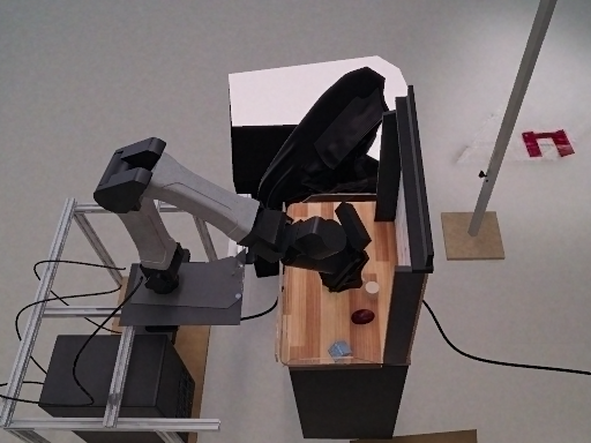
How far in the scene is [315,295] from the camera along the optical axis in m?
1.242

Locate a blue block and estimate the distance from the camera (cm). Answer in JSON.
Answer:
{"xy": [336, 347], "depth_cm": 115.5}

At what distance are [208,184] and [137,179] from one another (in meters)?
0.117

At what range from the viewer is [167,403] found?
1283mm

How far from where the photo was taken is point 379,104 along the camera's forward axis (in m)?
1.588

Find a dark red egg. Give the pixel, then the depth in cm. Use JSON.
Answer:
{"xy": [366, 314], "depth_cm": 119.3}

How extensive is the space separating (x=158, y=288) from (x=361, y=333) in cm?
41.9

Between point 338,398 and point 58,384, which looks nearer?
point 58,384

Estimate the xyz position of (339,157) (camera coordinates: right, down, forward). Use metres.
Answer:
(0.110, -0.159, 1.465)

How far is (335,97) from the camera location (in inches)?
63.42

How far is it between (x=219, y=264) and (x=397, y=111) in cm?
50.7

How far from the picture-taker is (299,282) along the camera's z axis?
4.146ft

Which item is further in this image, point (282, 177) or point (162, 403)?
point (282, 177)

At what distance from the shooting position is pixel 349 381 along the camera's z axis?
1.231m

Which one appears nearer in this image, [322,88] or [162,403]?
[162,403]

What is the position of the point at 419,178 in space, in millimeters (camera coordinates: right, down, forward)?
(189, -66, 898)

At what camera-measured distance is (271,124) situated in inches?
63.28

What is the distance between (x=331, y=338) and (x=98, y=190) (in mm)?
540

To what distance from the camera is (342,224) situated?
1036 millimetres
